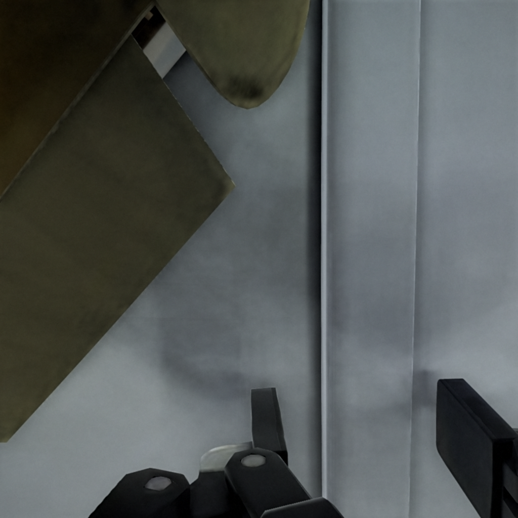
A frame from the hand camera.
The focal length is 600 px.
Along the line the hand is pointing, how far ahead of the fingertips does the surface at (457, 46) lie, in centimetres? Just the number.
1.2
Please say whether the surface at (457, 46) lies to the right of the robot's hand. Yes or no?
Yes.
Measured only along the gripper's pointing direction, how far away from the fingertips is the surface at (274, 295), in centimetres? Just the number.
1.9
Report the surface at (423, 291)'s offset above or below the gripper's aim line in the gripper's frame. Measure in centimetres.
up: 3.1
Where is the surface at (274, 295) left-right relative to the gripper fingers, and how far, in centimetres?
left: 2.1
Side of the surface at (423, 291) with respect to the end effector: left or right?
right
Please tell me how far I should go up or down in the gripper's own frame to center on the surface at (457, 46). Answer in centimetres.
up: 9.9
